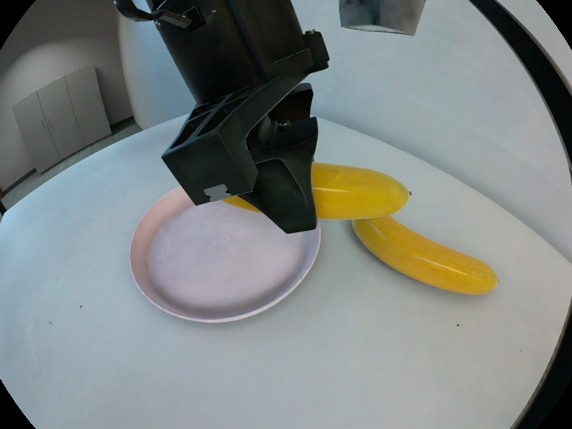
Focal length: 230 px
how far is it the surface at <90, 190> to the yellow banana at <363, 201>
A: 20.9 centimetres
B: 41.3 centimetres
B
whether the surface at <330, 317> is farther from the viewer than the surface at <191, 218>
A: Yes
B: No
B
How far is the yellow banana at <363, 201> from where the picture was taken?
A: 13.4 centimetres
B: 58.2 centimetres
C: 27.9 centimetres
D: 6.4 centimetres
A
Pick the nearer of the surface at <160, 219> and the surface at <86, 360>.
A: the surface at <86, 360>
B: the surface at <160, 219>
A
Straight-line distance, the surface at <86, 360> to the surface at <191, 218>?
A: 18.6 centimetres
B: 153.3 centimetres
C: 37.6 centimetres
D: 75.9 centimetres
A
what is distance of the surface at <90, 190> to the camera
A: 42.5 centimetres
B: 28.7 centimetres
C: 19.3 centimetres
D: 13.0 centimetres
B
Give the depth of the surface at <349, 94> relative to the camera.
A: 74.3 centimetres
B: 137.0 centimetres
C: 40.3 centimetres
C
What distance separates the surface at <160, 219> from the surface at <349, 94>?
A: 9.3 centimetres
B: 24.8 centimetres
C: 15.2 centimetres
D: 40.5 centimetres
D
